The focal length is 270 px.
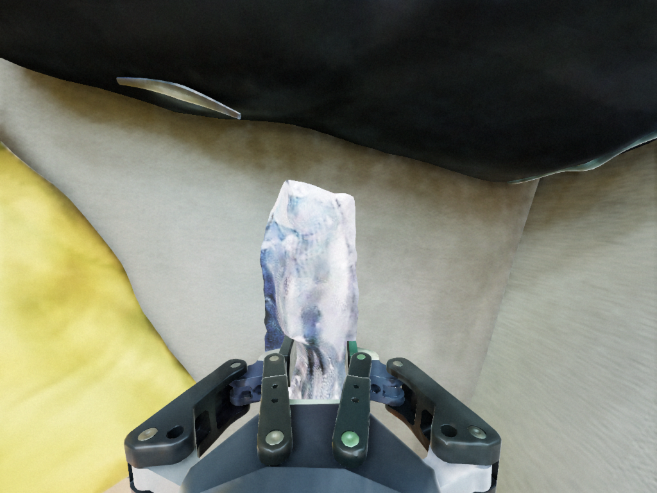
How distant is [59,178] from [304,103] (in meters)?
0.209

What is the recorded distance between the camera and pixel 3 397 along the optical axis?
17.3 cm

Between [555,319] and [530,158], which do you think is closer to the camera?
[530,158]

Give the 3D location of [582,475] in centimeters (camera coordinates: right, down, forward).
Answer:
(15.4, 13.9, 16.4)

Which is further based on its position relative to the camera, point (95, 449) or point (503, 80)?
point (95, 449)

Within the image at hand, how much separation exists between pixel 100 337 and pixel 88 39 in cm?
18.3

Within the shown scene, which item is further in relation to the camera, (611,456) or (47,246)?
(47,246)

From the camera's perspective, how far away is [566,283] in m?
0.199

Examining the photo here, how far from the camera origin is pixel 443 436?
0.317 ft

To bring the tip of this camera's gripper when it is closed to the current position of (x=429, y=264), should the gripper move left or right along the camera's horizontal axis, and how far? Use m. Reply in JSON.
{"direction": "right", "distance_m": 0.091}

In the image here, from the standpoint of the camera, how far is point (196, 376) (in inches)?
9.17

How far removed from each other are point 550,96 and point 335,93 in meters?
0.090

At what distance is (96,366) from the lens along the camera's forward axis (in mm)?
187

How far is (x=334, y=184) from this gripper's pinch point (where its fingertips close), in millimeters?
117

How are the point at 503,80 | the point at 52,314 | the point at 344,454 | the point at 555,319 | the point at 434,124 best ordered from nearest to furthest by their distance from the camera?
the point at 344,454
the point at 503,80
the point at 434,124
the point at 52,314
the point at 555,319

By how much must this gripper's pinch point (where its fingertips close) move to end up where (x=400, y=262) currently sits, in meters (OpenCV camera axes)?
(0.065, -0.053, 0.029)

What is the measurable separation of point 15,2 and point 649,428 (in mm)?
374

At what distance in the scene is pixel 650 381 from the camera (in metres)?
0.143

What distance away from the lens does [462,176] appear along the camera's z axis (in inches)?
8.60

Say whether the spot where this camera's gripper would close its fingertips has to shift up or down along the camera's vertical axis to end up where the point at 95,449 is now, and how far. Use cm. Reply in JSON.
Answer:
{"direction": "down", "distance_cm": 7.8}

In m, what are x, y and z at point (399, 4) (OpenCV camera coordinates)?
(0.026, -0.087, 0.097)

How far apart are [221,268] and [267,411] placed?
0.138 metres

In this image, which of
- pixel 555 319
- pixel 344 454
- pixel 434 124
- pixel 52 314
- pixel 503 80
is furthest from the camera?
pixel 555 319

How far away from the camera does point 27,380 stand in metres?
0.173

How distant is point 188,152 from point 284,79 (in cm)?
12.0

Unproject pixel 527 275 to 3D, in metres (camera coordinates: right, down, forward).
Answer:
(0.169, 0.024, 0.230)

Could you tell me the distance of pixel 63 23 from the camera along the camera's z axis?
130 millimetres
